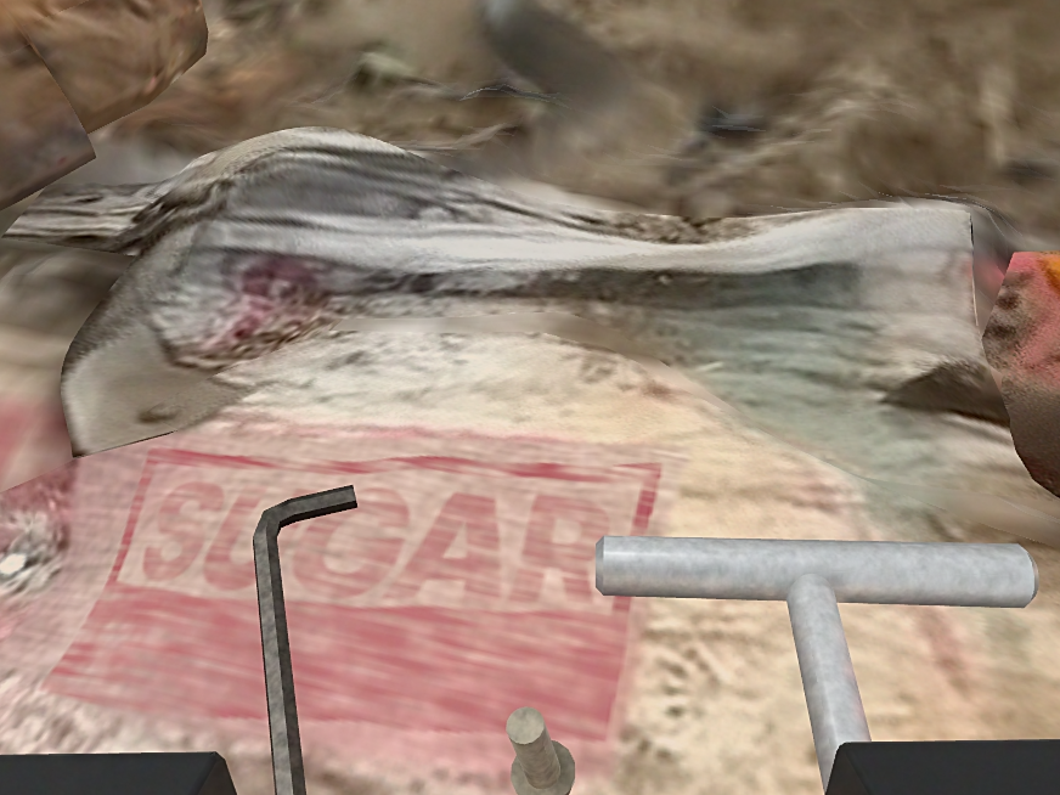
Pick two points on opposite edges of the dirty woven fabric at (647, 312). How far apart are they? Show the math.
Real span ≈ 32.3 cm
Endpoints: (110, 288), (978, 327)
Apparent span = √((978 - 110)² + (327 - 288)²) = 869 px
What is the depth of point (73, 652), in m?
0.200
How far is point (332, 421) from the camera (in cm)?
24.7
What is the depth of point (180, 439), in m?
0.243
